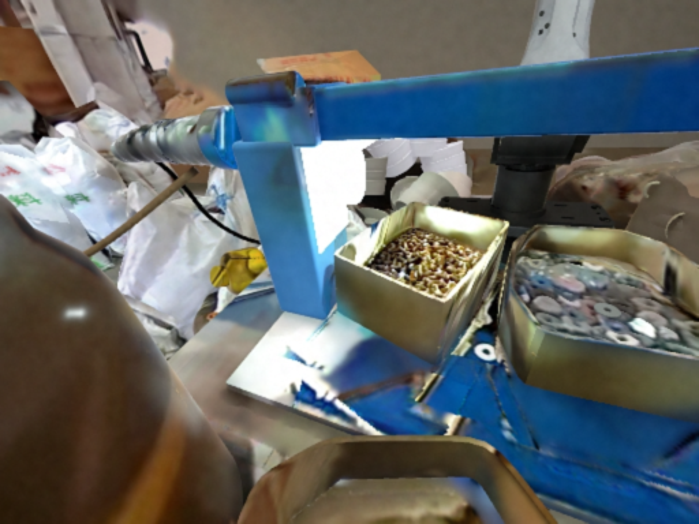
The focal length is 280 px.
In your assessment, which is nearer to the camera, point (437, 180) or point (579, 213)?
point (579, 213)

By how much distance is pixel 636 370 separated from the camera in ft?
0.47

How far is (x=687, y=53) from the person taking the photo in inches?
3.74

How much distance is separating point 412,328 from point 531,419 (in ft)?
0.27

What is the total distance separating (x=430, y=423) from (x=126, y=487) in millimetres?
141

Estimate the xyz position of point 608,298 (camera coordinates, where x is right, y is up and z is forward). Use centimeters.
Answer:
(18.8, -2.6, 20.5)

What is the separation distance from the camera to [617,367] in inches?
5.81

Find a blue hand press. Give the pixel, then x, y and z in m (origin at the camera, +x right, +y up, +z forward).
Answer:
(310, 367), at (-0.028, -0.076, 0.202)

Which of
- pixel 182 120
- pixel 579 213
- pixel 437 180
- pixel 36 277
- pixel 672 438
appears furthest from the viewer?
pixel 437 180

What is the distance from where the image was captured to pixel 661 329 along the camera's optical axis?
0.18 metres

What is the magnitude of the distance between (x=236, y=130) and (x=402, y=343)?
0.20 metres

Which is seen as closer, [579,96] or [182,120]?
[579,96]

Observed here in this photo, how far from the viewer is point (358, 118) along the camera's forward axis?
14.7 cm

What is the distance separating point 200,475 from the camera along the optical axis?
0.11 meters

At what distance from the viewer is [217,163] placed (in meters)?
0.21

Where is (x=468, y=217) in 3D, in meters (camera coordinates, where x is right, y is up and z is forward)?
(0.109, 0.041, 0.258)

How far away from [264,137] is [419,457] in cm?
19.0

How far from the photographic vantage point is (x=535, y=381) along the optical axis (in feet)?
0.56
